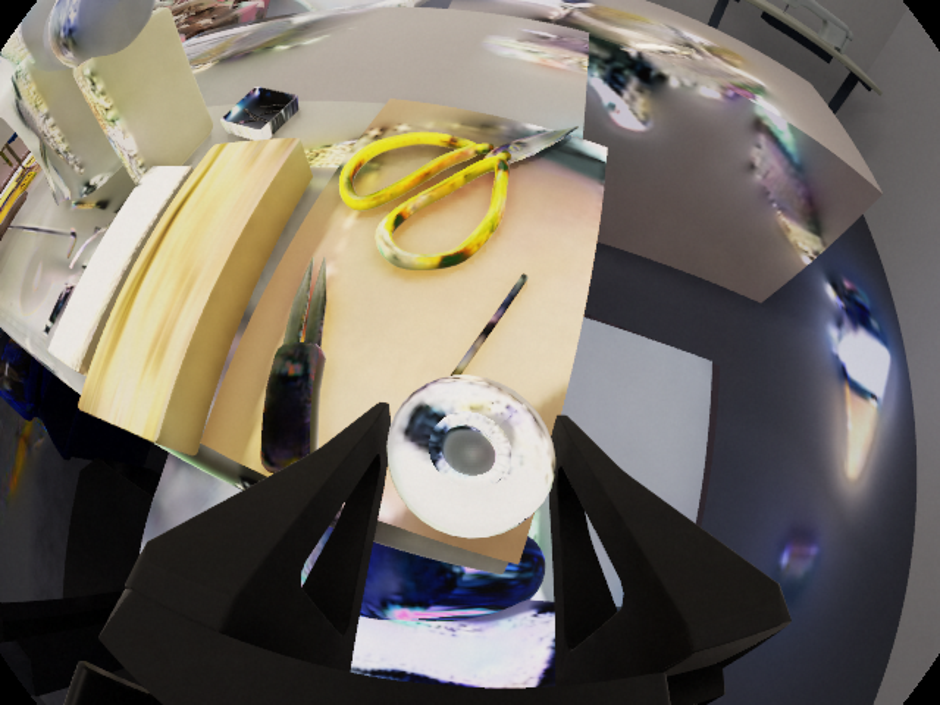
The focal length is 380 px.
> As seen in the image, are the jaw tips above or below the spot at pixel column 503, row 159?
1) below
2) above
1
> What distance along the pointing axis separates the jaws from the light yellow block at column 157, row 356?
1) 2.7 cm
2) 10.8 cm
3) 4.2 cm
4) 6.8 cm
1
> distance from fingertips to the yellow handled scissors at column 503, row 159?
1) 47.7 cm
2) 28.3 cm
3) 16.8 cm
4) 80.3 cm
3
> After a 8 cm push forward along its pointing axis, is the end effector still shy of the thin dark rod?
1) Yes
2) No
2
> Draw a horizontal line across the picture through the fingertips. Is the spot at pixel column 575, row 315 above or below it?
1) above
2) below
1
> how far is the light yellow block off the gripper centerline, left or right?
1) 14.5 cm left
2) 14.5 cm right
1
